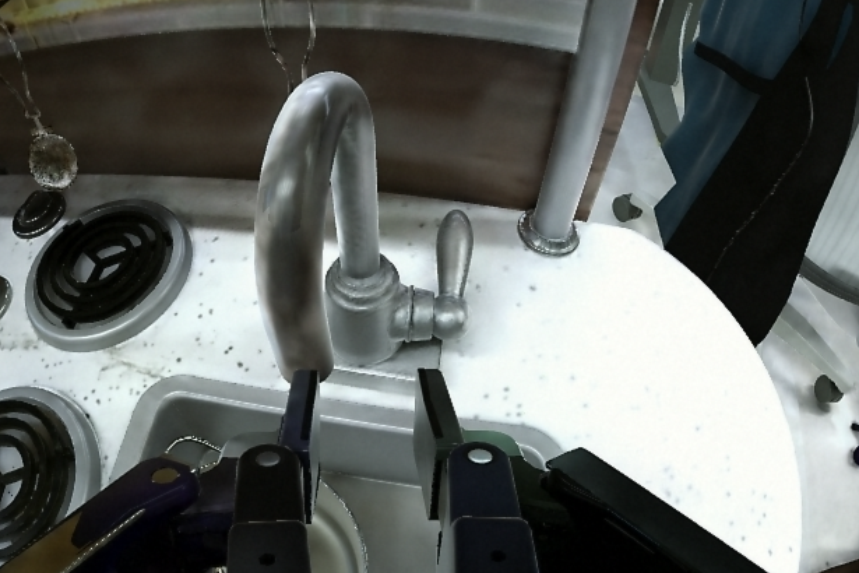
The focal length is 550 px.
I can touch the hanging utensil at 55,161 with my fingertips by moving 21.8 cm left, 5.6 cm up and 24.4 cm forward.
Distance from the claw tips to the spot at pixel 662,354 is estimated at 25.9 cm.
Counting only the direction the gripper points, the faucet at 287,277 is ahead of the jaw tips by 1.0 cm.
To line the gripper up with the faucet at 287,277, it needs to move 2.1 cm left.
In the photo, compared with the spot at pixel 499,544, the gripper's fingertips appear higher.
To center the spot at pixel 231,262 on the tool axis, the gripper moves 8.6 cm left and 2.3 cm down.
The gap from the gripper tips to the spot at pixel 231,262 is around 25.2 cm.
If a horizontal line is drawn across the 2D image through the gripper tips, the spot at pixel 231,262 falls above it.
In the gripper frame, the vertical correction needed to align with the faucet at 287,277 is 3.2 cm up.
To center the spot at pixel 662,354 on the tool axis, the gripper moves 19.6 cm right and 5.9 cm down.
